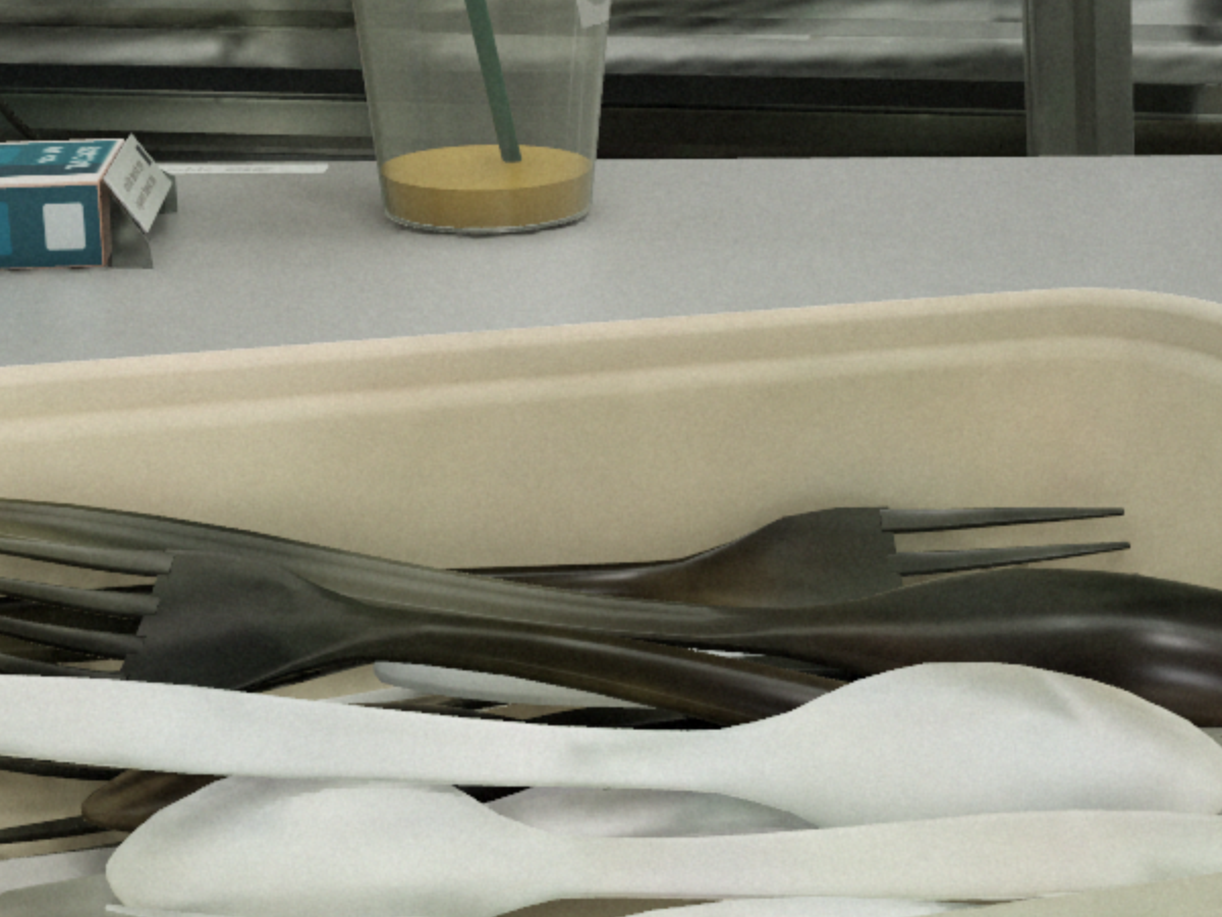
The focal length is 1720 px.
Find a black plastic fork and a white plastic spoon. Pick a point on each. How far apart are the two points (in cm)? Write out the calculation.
Black plastic fork: at (231, 638), depth ≈ 21.7 cm
White plastic spoon: at (1001, 746), depth ≈ 19.4 cm
Difference across the image ≈ 9.2 cm
Depth difference = 21.7 - 19.4 = 2.3 cm
Distance = √(difference across the image² + depth difference²) = √(9.2² + 2.3²) = 9.5 cm
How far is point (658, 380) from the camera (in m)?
0.255
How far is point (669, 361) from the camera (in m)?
0.256
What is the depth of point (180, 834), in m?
0.191
